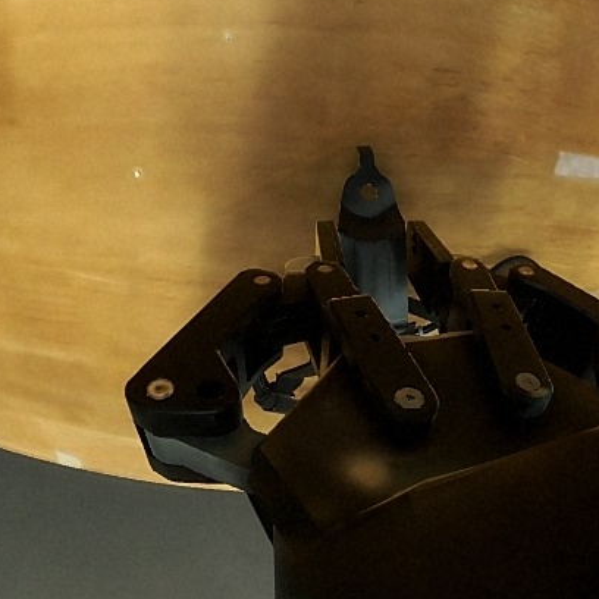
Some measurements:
camera to the point at (x=228, y=496) distance pls Answer: roughly 61.2 centimetres
Kindly provide the distance between the point at (x=87, y=585) and the point at (x=400, y=593). Answer: roughly 62.7 centimetres
How much distance separates the camera from the point at (x=400, y=593)? Answer: roughly 3.7 centimetres
Please tell me the depth of the point at (x=87, y=585) as seen from the camera. Answer: roughly 45.1 centimetres
Is distance camera to the point at (x=247, y=426) smaller than 18 centimetres? Answer: yes
Pick the nearer of the point at (x=77, y=169) and the point at (x=464, y=464). Answer: the point at (x=464, y=464)
So how far away from us is the point at (x=398, y=78) in this picture? Answer: roughly 15.8 centimetres
